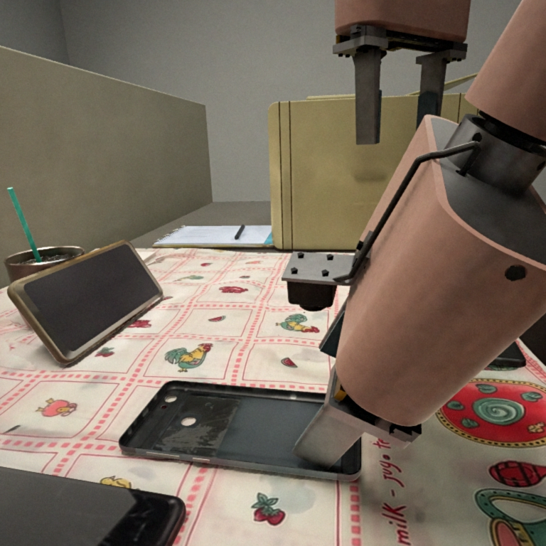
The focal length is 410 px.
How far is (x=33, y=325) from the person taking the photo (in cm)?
35.0

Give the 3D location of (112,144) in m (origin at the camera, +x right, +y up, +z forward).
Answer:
(-0.336, 0.269, 0.854)

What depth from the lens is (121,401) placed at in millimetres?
310

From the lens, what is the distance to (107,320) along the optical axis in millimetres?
418

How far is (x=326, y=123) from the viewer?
0.660 metres

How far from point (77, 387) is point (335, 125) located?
53.4 cm

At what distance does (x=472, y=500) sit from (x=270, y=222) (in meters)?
0.857

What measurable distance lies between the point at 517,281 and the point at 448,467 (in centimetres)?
16.9

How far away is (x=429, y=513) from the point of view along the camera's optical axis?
0.206 metres

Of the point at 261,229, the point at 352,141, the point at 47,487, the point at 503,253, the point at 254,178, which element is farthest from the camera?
the point at 254,178

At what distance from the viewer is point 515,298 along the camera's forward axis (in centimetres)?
11.4

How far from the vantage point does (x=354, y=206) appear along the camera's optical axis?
0.694 meters

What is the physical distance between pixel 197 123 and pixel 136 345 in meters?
1.112

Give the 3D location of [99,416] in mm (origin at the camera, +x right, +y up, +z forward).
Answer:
(-125, -104, 293)

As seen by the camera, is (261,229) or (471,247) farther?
(261,229)

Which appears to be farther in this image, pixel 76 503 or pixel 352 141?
pixel 352 141

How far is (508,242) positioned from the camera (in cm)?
11.5

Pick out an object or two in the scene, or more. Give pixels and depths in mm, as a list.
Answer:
- leaning phone (114, 273): 460 mm
